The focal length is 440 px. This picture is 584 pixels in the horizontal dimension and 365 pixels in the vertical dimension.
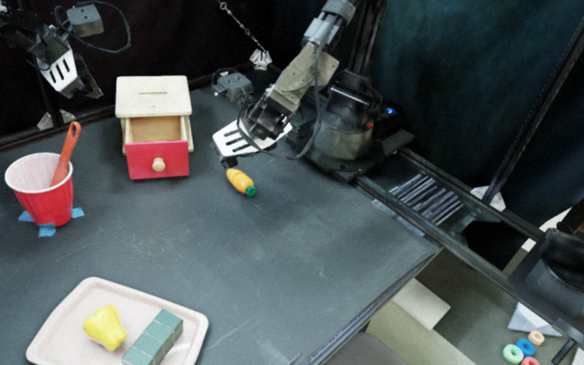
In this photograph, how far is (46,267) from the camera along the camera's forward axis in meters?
0.728

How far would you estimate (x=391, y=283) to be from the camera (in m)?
0.795

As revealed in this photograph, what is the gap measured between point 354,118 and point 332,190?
16.3 centimetres

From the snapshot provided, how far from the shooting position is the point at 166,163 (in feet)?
2.903

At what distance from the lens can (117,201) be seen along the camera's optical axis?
2.813 ft

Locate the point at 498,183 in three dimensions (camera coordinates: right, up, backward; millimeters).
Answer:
(433, -2, -936)

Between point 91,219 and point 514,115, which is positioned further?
point 514,115

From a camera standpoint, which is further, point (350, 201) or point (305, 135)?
point (305, 135)

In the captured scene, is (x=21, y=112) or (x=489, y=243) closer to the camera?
(x=21, y=112)

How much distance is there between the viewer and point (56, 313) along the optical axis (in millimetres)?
657

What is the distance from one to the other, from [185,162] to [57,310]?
0.356 metres

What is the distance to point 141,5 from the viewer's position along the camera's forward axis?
0.975 meters

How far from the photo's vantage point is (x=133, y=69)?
1050 mm

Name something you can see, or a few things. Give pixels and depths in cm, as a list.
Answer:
- orange-red utensil (56, 177): 76.4 cm
- dark green block (157, 351): 60.6 cm
- yellow toy bell pepper (112, 334): 62.0 cm
- wooden box (144, 98): 93.4 cm

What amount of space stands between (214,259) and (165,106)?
1.151 ft

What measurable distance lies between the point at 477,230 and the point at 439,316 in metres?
0.229

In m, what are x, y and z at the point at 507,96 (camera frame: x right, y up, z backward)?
(0.419, 0.167, -0.868)

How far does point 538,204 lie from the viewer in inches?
37.07
